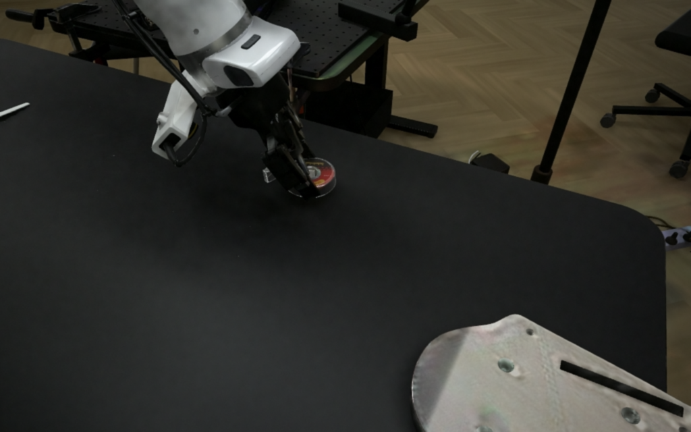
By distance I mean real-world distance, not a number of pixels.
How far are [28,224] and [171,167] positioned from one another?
18.4 cm

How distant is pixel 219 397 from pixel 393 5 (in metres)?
0.95

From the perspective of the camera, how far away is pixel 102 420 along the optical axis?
406 millimetres

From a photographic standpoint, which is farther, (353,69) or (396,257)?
(353,69)

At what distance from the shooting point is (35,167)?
26.55 inches

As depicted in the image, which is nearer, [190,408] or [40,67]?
[190,408]

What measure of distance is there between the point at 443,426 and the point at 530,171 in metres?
1.73

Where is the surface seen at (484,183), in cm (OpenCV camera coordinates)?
(18.9, -4.4, 65.4)

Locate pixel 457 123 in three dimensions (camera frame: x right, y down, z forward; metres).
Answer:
(0.517, -0.424, 2.212)

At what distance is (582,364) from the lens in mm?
428

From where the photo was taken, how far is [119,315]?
487 millimetres

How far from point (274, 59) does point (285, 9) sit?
69.2cm

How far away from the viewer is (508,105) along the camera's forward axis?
234.3 cm

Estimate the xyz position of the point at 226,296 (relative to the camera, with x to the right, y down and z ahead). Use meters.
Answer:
(-0.125, 0.085, 0.506)

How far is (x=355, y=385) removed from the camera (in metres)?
0.43

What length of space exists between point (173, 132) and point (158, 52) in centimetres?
8.4

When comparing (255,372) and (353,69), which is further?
(353,69)

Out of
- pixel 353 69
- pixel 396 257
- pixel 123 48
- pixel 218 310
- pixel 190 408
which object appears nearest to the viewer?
pixel 190 408

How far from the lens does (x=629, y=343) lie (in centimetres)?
46.7

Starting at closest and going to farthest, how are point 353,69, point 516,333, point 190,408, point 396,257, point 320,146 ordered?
point 190,408, point 516,333, point 396,257, point 320,146, point 353,69

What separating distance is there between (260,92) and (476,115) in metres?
1.93

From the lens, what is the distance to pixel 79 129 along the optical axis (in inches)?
29.44

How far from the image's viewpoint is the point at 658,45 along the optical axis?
183.9 centimetres
